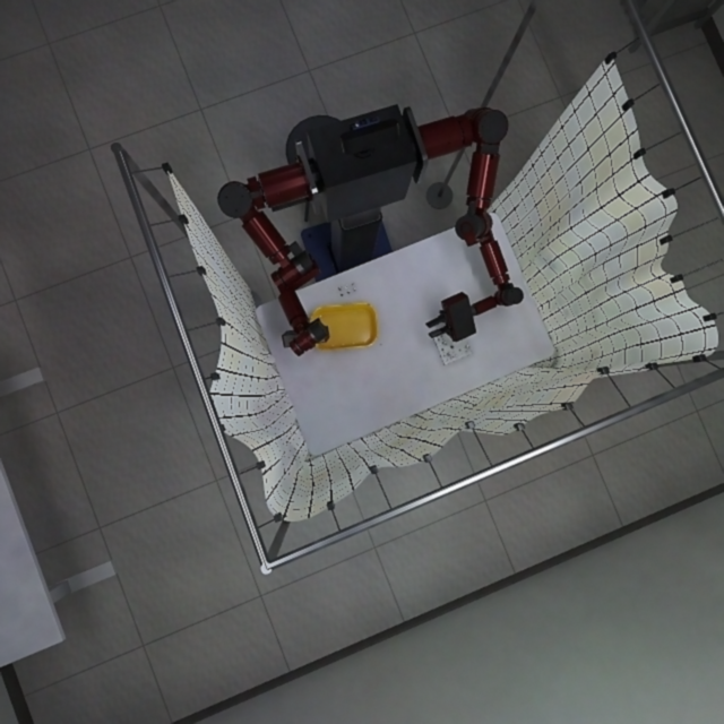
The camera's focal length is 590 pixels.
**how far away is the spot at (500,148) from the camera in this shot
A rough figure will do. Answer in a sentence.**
The spot at (500,148) sits about 3.1 m away.

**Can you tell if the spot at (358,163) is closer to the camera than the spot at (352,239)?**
yep

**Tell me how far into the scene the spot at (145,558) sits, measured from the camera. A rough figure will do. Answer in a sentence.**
It's about 2.8 m away.

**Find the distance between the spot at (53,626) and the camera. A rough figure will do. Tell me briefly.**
Roughly 2.1 m from the viewpoint.

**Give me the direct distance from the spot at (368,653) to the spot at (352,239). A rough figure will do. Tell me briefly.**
Close to 1.9 m.

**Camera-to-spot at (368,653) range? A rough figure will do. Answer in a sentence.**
The camera is 2.7 m from the spot at (368,653).

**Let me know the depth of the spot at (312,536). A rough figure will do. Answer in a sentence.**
The camera is 2.9 m from the spot at (312,536).

